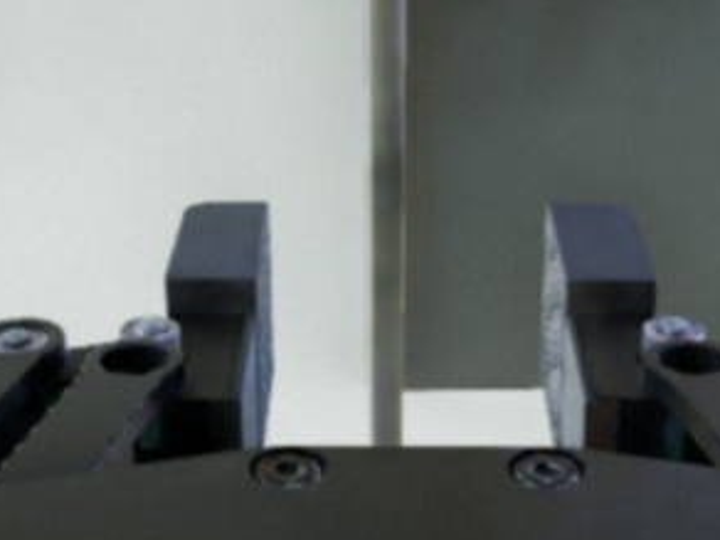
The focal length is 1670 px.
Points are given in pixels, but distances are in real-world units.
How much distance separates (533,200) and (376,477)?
9.3 cm

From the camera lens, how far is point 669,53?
18.2 centimetres

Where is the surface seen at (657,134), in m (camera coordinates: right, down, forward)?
(0.034, -0.015, 0.188)

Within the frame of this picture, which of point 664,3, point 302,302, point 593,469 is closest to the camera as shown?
point 593,469

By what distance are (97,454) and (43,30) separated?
0.259 ft

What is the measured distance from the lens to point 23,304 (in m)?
0.201

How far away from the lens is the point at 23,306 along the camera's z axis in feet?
0.659

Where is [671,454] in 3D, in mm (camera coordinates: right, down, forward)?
(24, 14, 131)

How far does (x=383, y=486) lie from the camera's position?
103mm

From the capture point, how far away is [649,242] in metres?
0.196

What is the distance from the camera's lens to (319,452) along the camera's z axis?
10.7 centimetres

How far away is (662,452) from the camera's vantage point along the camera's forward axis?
5.08 inches

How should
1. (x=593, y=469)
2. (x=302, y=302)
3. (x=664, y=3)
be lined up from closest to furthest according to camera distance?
(x=593, y=469) < (x=664, y=3) < (x=302, y=302)

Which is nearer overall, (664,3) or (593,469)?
(593,469)

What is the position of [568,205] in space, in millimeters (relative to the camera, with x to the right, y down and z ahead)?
(19, -6, 156)

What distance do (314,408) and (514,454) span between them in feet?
0.343

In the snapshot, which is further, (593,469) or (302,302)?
(302,302)

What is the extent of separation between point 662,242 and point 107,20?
0.226 ft

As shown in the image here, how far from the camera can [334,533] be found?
98 mm

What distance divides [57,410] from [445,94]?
78 mm

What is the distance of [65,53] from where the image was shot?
182 mm
